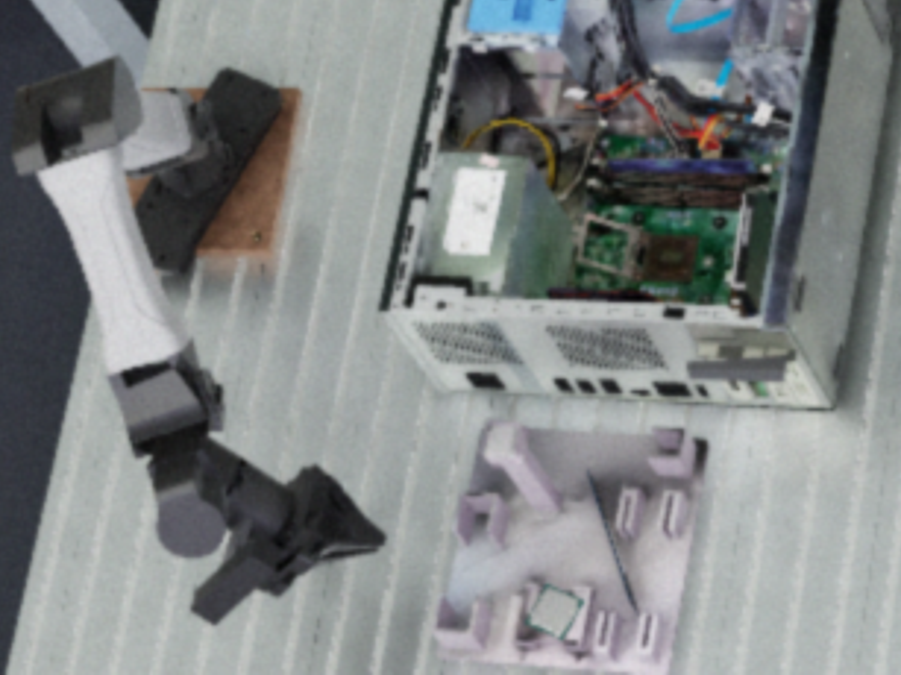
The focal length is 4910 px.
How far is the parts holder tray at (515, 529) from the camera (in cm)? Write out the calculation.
Real size ~ 21.1 cm
Edges: (547, 665), (589, 431)
Apparent size = sqrt((589 - 547)**2 + (665 - 431)**2) = 238 px
Distance from the camera = focal length * real size / apparent size = 4910 * 21.1 / 238 = 435.3 cm
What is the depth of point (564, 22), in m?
4.29
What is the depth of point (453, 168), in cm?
424.6
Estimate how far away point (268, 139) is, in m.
4.49
